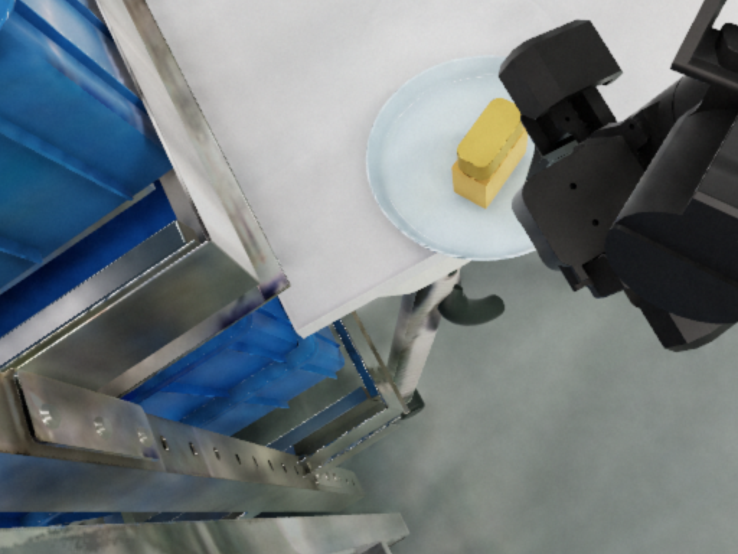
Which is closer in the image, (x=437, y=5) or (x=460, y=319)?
(x=437, y=5)

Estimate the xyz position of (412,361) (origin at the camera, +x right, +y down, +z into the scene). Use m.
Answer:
(0.062, 0.117, 0.923)

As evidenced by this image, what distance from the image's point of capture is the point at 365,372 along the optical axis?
90.4 cm

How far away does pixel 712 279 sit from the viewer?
0.22 meters

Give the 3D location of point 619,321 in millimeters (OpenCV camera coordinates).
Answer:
(465, 82, 1210)

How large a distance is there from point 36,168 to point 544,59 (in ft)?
0.92

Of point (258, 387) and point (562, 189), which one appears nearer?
point (562, 189)

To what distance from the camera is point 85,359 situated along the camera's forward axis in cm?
38.9

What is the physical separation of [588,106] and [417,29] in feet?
0.92

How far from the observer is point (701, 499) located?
1090 millimetres

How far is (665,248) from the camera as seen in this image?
0.744 feet

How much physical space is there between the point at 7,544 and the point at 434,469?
99.3 centimetres

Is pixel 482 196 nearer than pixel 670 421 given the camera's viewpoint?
Yes

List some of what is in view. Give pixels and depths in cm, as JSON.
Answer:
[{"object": "yellow block", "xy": [495, 129], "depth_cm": 46.8}]

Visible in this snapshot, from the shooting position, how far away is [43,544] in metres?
0.28

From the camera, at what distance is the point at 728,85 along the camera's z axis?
22.3 cm

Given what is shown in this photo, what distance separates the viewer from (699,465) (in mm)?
1107

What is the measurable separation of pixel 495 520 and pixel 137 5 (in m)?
0.96
